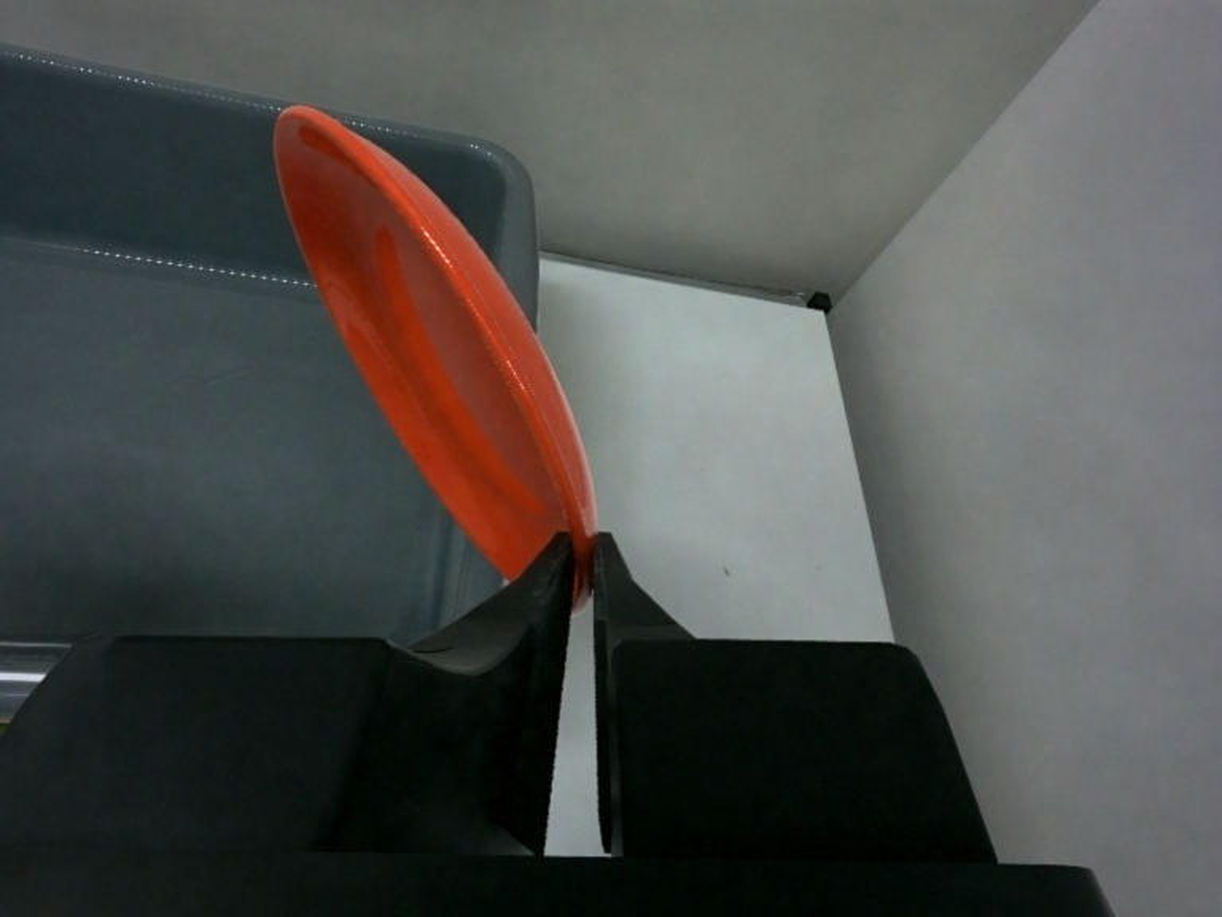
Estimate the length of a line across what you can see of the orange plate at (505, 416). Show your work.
Actual span ~ 12.0 cm
Edges: (303, 106), (590, 598)
Span in the image = sqrt((590 - 303)**2 + (598 - 106)**2) = 570 px
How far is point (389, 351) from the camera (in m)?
0.221
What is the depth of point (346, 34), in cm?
42.1
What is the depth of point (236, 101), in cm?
36.7
